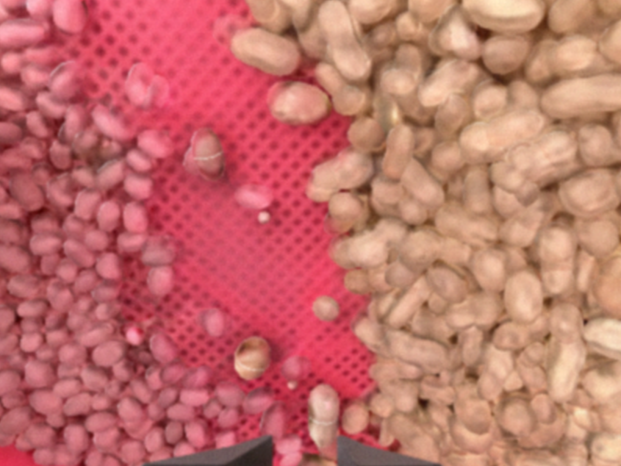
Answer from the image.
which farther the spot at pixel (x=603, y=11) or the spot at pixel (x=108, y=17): The spot at pixel (x=108, y=17).
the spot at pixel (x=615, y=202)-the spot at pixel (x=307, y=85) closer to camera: The spot at pixel (x=615, y=202).
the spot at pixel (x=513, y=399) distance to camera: 0.246 meters.
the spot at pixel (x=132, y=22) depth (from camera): 0.215 meters.
